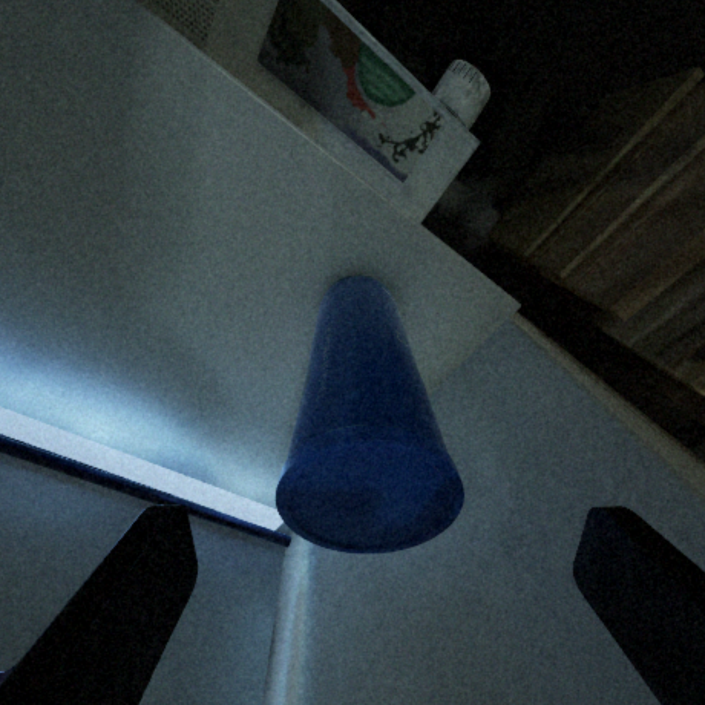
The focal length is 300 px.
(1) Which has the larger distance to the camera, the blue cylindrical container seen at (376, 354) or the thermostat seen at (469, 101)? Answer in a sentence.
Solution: The thermostat, it's more distant.
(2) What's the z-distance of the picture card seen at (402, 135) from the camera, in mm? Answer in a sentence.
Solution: It's 371 millimetres away.
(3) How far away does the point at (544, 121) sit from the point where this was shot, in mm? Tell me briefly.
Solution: Estimated at 868 millimetres.
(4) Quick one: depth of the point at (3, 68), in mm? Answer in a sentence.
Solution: That's 210 millimetres.
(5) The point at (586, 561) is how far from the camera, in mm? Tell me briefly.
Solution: Close to 65 millimetres.
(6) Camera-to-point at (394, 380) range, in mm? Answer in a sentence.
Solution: It's roughly 142 millimetres from the lens.
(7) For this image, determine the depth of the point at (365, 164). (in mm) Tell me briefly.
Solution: Looks like 387 millimetres.
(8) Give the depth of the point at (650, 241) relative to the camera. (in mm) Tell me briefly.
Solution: 598 millimetres or so.
